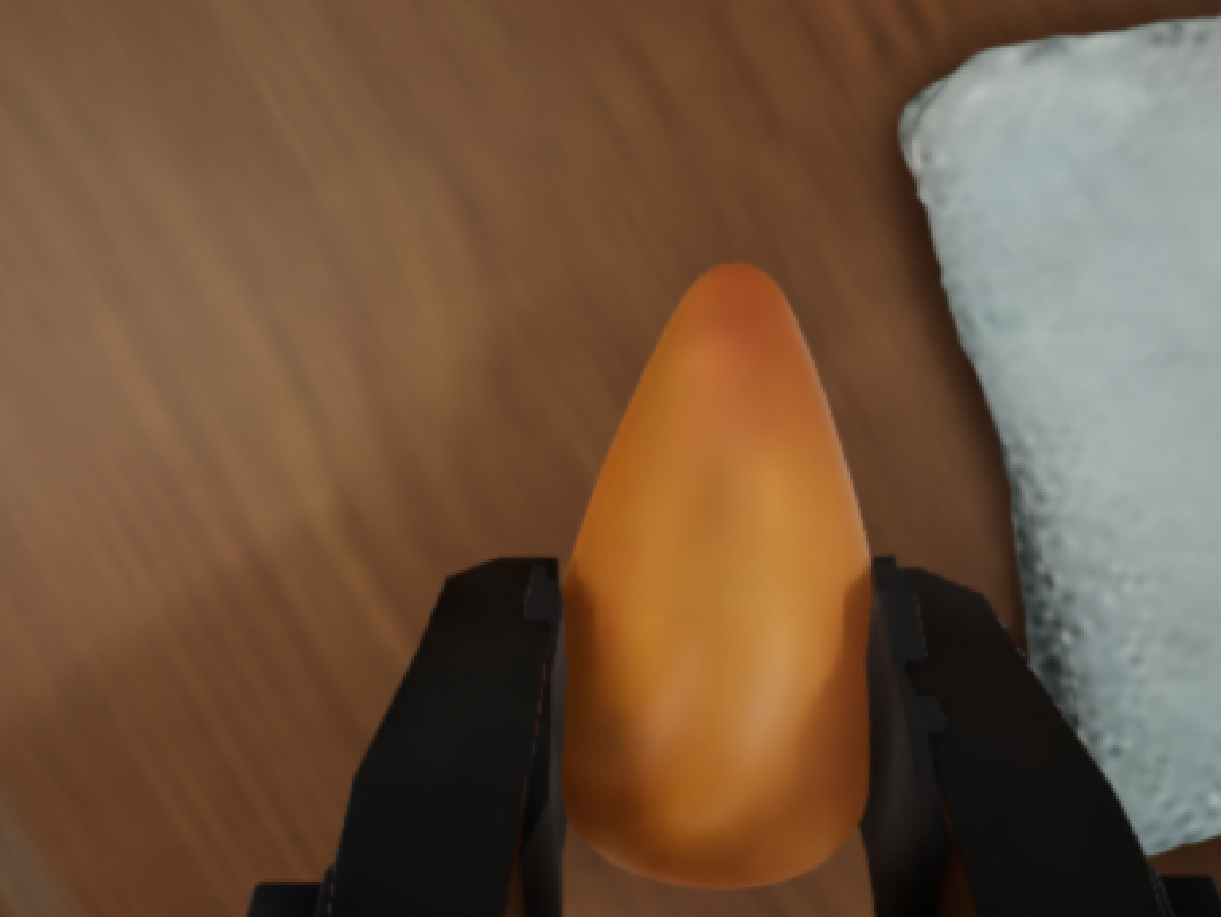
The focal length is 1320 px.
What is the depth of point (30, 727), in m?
0.185
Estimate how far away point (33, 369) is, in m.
0.181
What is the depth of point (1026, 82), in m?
0.166
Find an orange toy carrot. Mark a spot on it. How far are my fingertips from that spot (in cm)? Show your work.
Where the fingertips would meet: at (713, 647), depth ≈ 12.5 cm
Orange toy carrot: at (773, 732), depth ≈ 10.9 cm
Ahead = object depth - fingertip depth = 10.9 - 12.5 = -1.6 cm
Right of the fingertips ≈ 0.4 cm
Down from the fingertips ≈ 0.5 cm
Straight-line distance = sqrt(ahead^2 + right^2 + down^2) = sqrt((-1.6)^2 + 0.4^2 + 0.5^2) = 1.7 cm
